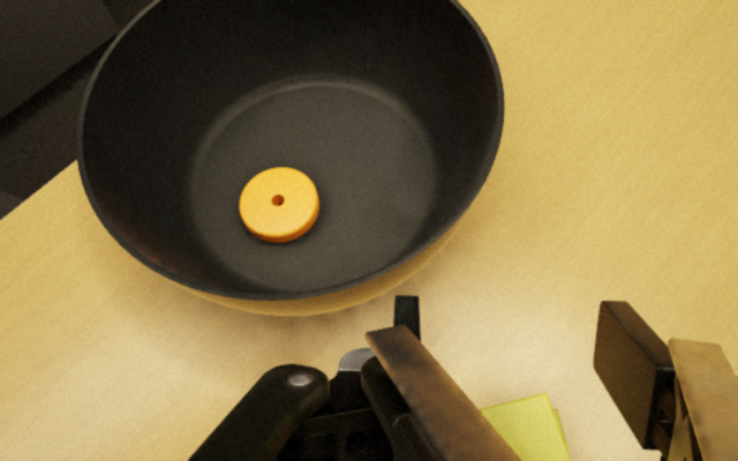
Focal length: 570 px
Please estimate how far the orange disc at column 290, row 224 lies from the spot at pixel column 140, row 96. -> 9.1cm.
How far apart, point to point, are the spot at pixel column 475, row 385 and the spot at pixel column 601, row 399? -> 5.2cm.
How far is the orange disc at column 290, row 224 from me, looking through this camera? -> 26.7cm.
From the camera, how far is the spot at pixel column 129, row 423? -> 24.6cm.
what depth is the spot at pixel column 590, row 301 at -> 25.8cm.
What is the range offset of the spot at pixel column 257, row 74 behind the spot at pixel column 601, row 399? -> 6.7cm.
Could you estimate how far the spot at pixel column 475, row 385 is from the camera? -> 24.5cm.
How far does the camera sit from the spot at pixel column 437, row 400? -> 9.5cm.
